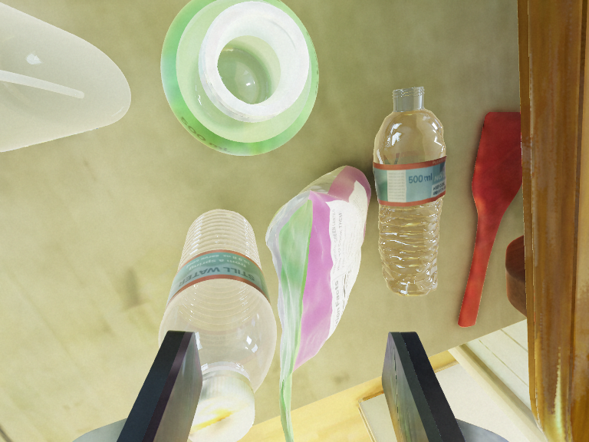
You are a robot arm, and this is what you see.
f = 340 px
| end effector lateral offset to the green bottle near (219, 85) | left by 0.018 meters |
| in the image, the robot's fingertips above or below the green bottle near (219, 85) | below |
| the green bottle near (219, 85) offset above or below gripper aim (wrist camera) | up by 0.069 meters |
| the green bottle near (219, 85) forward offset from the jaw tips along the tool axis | 0.018 meters |
